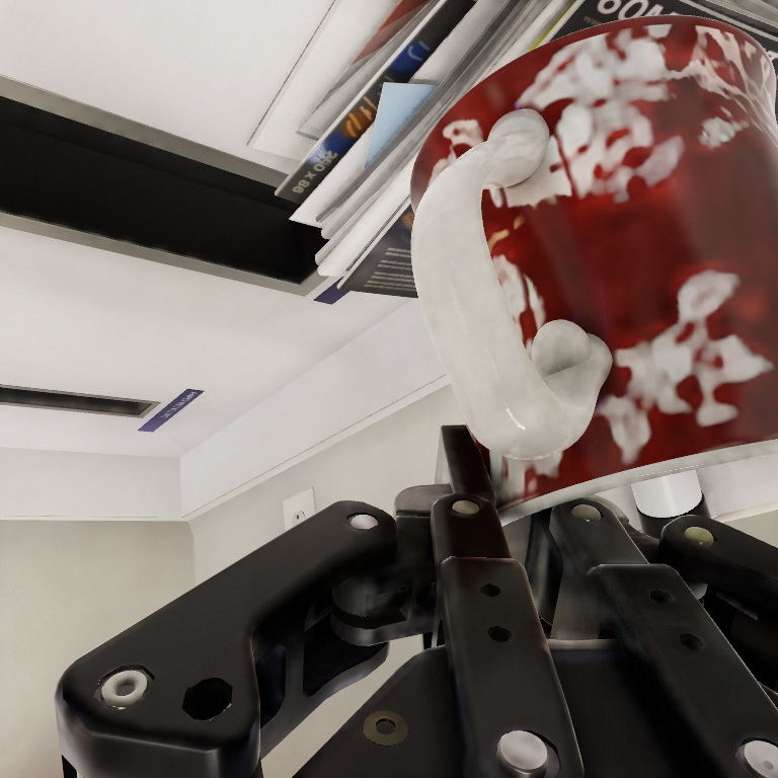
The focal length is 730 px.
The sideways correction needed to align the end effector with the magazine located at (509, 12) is 0.048 m right.
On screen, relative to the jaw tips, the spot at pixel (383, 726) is lower.
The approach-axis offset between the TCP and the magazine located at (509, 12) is 0.257 m.
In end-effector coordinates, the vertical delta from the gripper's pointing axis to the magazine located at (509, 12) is 0.127 m up.
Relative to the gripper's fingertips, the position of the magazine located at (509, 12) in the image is higher.
